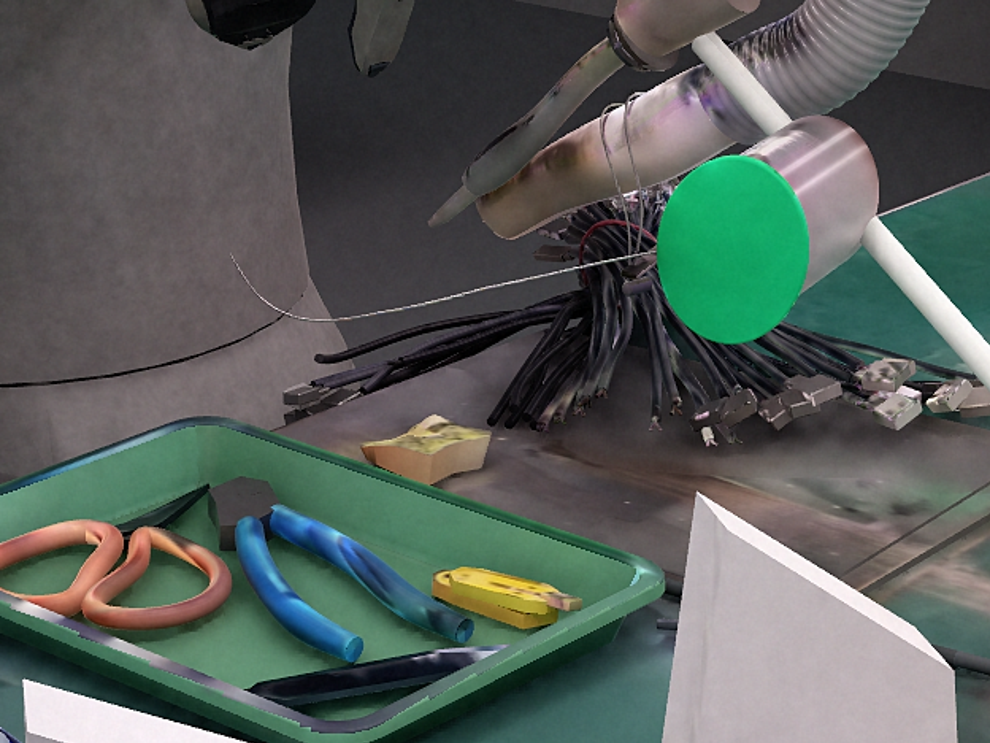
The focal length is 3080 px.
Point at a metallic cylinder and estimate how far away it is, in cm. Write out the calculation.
Pixel: (781, 227)
Edge pixels: (671, 306), (858, 134)
Span in pixels = √((858 − 671)² + (306 − 134)²) = 254 px
True span ≈ 8.7 cm
Distance = focal length × true span ÷ span in pixels = 3080 × 8.7 ÷ 254 = 105.5 cm
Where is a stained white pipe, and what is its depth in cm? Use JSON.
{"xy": [665, 146], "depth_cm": 112.7}
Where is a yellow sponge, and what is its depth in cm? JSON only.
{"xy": [429, 451], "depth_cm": 112.2}
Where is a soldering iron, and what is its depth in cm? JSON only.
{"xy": [560, 99], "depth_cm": 113.2}
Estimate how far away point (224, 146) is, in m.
1.289
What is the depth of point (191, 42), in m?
1.266
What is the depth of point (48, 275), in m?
1.259
